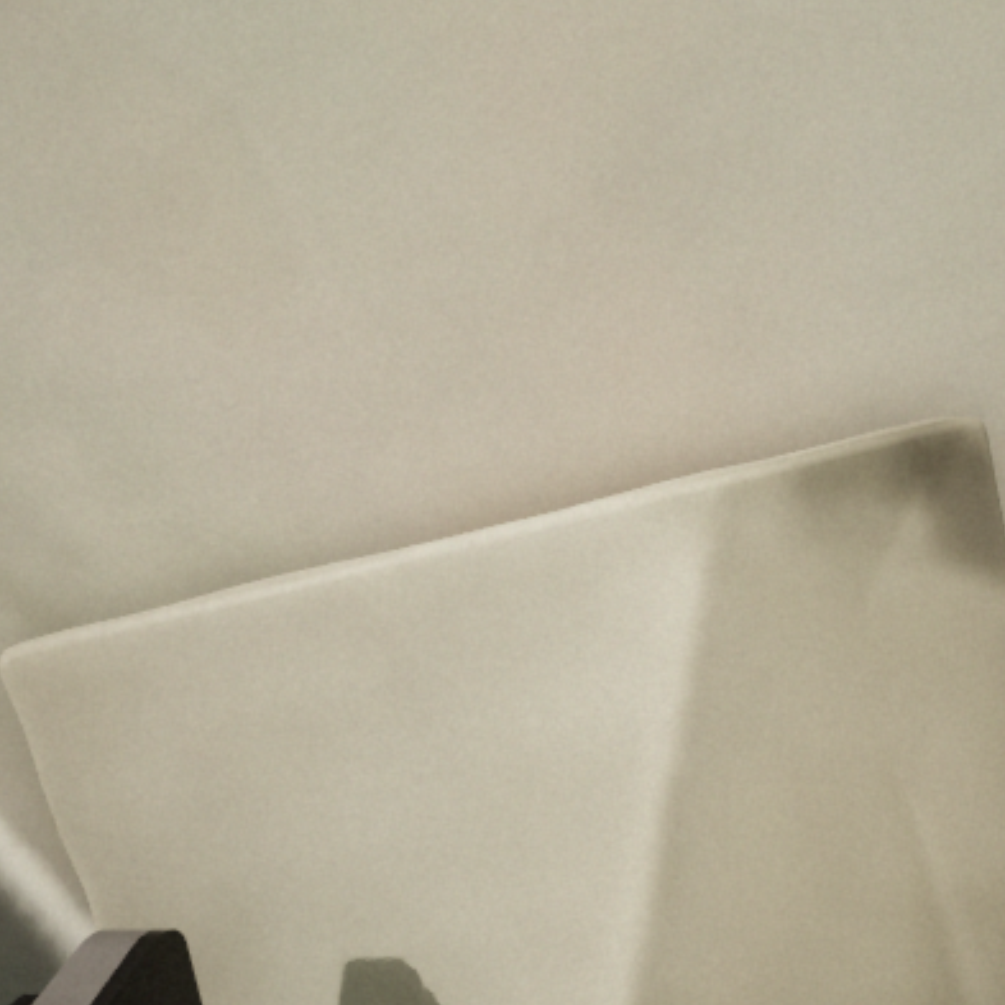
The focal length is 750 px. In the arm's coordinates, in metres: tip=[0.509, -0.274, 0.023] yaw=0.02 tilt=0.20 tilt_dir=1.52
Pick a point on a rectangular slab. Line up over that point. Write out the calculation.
Rectangular slab: at (755, 842)
Spot straight below the gripper: (607, 863)
Offset right in the picture ≈ 0.019 m
Offset up in the picture ≈ 0.003 m
Picture right, in the arm's axes = (cos(yaw), sin(yaw)) = (cos(0.02), sin(0.02)) = (1.000, 0.020)
Picture up, in the arm's axes = (-sin(yaw), cos(yaw)) = (-0.020, 1.000)
Move = offset right × picture right + offset up × picture up = 0.019 × (1.000, 0.020) + 0.003 × (-0.020, 1.000) = (0.019, 0.003) m
Goal = tip + move = (0.509, -0.274) + (0.019, 0.003) = (0.528, -0.271) m
Distance to move = √(0.019² + 0.003²) = 0.019 m
Lined up to begin with (within 0.02 m)? 0.019 < 0.02, so yes
